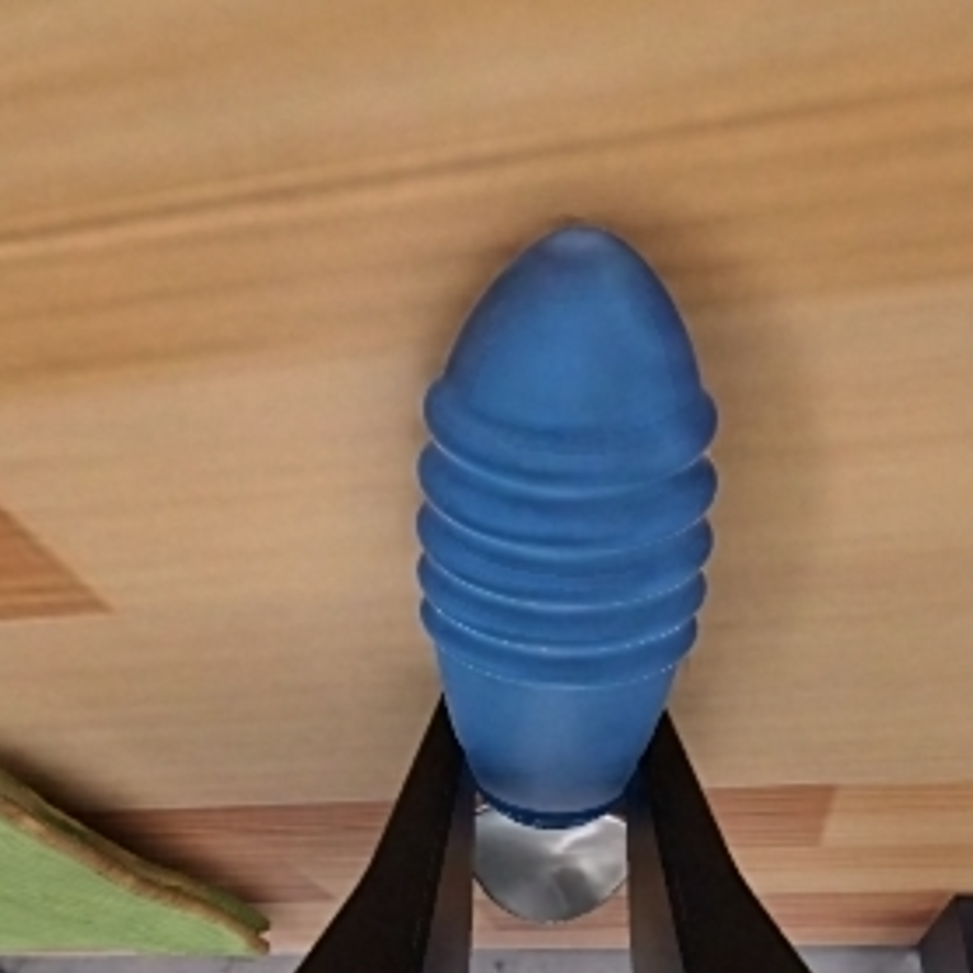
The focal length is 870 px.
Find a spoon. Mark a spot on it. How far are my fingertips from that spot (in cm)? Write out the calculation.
Where the fingertips would meet: pixel (558, 719), depth ~ 10.4 cm
Spoon: pixel (575, 635), depth ~ 6.8 cm
Ahead = object depth - fingertip depth = 6.8 - 10.4 = -3.6 cm
Right of the fingertips ~ 0.1 cm
Down from the fingertips ~ -1.1 cm
Distance = sqrt(ahead**2 + right**2 + down**2) = sqrt((-3.6)**2 + 0.1**2 + (-1.1)**2) = 3.8 cm
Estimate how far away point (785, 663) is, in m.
0.10
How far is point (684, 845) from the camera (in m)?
0.08
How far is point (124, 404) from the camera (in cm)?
7.3
